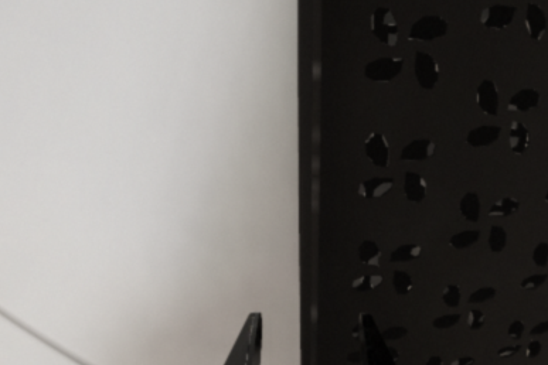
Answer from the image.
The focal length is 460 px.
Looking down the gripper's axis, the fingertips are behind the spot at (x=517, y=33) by 2.3 cm.
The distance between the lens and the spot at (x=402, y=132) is 10.0 cm.
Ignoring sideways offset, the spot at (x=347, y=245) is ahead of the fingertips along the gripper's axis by 1.5 cm.
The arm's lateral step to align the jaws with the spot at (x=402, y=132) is 2.1 cm to the right.
